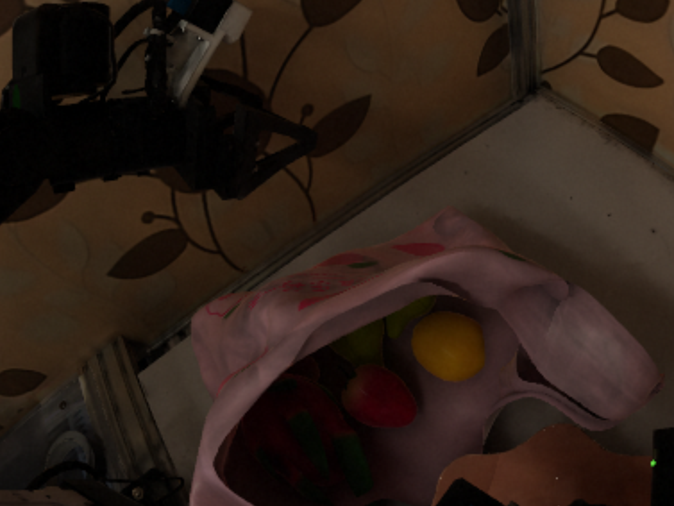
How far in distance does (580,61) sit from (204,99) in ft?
1.74

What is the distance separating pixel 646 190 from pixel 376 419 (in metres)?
0.43

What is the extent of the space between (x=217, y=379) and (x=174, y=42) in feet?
0.93

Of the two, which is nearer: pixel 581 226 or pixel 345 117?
pixel 581 226

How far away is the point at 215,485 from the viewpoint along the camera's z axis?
26.5 centimetres

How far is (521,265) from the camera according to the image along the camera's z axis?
273mm

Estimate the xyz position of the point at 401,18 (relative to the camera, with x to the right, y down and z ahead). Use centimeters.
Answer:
(7.3, -29.3, 58.1)

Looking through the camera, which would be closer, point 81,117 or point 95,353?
point 81,117

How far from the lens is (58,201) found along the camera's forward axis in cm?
49.5

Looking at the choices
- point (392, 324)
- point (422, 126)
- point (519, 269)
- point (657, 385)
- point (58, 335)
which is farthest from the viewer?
point (422, 126)

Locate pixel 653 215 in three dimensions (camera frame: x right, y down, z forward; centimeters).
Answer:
(37.3, -4.8, 51.5)

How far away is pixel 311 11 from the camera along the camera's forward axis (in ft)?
1.70

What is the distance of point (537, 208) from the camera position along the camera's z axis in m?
0.57

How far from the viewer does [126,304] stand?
62.8 centimetres

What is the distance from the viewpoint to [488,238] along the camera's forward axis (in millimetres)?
407

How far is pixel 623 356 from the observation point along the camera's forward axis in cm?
28.5

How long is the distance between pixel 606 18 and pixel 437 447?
55.3 centimetres
